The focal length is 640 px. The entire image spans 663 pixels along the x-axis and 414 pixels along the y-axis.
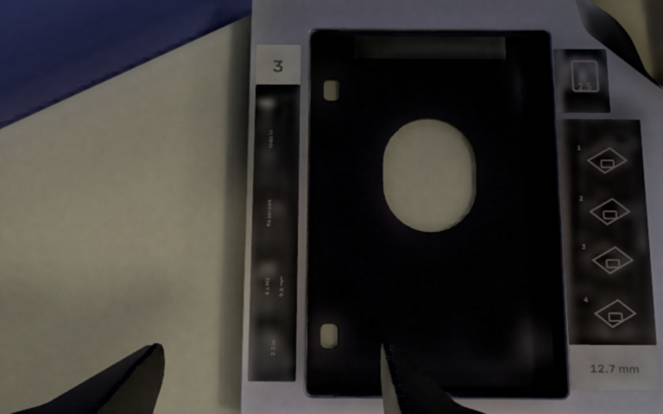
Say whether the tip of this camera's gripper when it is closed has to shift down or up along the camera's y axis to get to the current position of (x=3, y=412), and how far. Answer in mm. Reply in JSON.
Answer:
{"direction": "down", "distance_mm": 33}

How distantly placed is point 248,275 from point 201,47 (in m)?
0.077

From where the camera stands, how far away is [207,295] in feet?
0.629

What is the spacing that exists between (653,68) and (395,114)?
0.085 metres

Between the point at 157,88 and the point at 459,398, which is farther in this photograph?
the point at 157,88

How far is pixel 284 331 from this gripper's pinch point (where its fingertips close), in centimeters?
6.4

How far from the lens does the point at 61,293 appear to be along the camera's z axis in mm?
192

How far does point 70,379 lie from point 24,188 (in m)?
0.060

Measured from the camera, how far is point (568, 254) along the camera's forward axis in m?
0.181

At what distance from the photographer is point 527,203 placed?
194mm

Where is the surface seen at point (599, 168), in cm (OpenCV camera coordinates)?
(7.8, -1.1, 18.5)

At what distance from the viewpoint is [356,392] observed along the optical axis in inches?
7.18

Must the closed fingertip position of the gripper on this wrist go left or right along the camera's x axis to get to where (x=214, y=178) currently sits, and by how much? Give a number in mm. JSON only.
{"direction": "left", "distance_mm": 26}

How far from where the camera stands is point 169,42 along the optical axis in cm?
22.3

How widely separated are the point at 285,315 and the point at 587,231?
90 millimetres

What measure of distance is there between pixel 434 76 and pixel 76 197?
11.8 cm

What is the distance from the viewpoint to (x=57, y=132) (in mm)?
200

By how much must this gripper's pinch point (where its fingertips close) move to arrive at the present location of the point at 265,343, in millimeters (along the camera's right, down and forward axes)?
(-8, 11, 63)

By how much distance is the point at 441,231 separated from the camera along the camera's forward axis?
0.193 metres

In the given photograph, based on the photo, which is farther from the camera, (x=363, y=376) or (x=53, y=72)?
(x=53, y=72)

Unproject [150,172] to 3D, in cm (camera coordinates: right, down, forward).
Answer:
(-5.6, -1.1, 19.8)

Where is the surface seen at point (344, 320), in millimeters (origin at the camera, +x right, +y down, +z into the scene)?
(4, 34, 188)

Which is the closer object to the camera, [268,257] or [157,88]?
[268,257]

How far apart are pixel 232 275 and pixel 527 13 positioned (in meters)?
0.120

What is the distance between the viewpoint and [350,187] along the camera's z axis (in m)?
0.195
